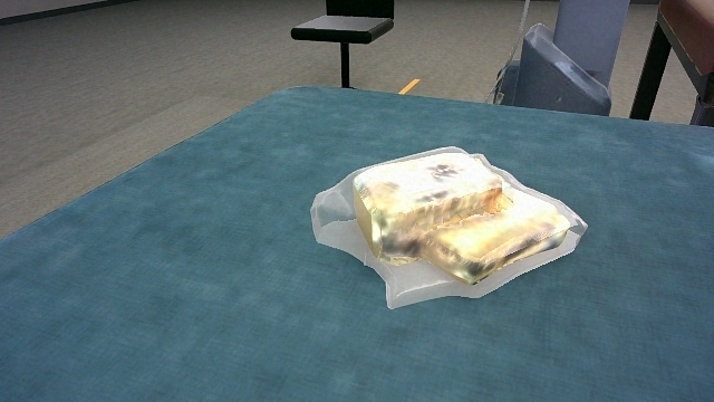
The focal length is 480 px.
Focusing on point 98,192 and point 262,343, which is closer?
point 262,343

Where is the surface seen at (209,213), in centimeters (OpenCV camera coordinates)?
(-10.0, 0.9, 32.4)

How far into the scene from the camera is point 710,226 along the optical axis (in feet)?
0.989

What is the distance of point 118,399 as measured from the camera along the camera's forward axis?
19.7 centimetres

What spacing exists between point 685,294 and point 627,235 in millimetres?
55

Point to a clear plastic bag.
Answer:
(392, 208)

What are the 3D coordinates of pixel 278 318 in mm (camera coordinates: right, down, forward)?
(-39, 58, 236)

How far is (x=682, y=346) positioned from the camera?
0.216 meters

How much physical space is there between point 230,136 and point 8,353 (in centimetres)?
26.2

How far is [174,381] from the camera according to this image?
20.4 cm

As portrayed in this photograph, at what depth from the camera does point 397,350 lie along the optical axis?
21.7 cm

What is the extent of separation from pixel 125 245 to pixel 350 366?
0.169m

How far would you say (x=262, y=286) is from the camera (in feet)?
0.844

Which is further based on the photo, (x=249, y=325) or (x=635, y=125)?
(x=635, y=125)

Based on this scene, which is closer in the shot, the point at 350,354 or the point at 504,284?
the point at 350,354

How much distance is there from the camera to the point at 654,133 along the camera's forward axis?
43.5 centimetres

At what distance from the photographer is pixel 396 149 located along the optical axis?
41.3 centimetres

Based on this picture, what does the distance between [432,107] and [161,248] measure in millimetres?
320
